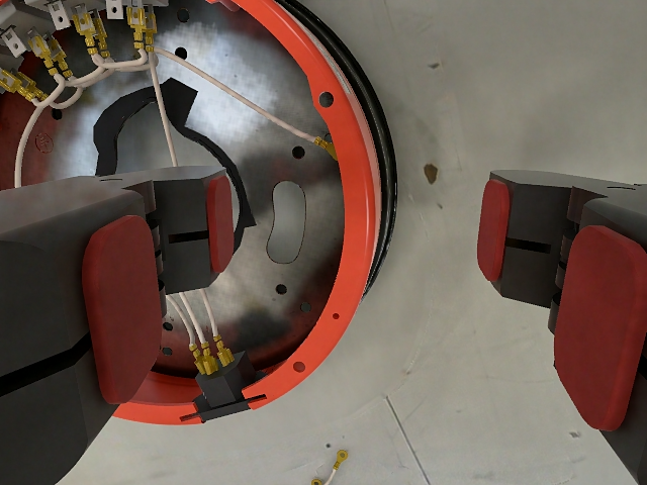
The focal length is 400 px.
Q1. What's the depth of point (237, 248) in this frame? Answer in centimeters. A rough figure will do. Answer in a sentence.
A1. Point (237, 248) is at a depth of 21 cm.

Q2. Compute the depth difference, point (280, 45) minus point (209, 213). Answer in centimeters. A rough figure will do. Answer in a sentence.
A2. The additional distance from the camera to point (280, 45), beyond point (209, 213), is 5 cm.

Q3. Can you tell me which is farther away, point (631, 396) or point (107, 136)? Answer in a sentence.
A3. Looking at point (631, 396) and point (107, 136), the one further back is point (107, 136).

Q4. Depth reading at point (313, 62)? Answer in centimeters. A rough figure will do. Answer in a sentence.
A4. The z-distance from the camera to point (313, 62) is 15 cm.

Q5. Tell me the distance between the camera and point (50, 416). Answer in centimeters. A rough figure will do. Answer in a sentence.
A5. The picture puts point (50, 416) at a depth of 6 cm.

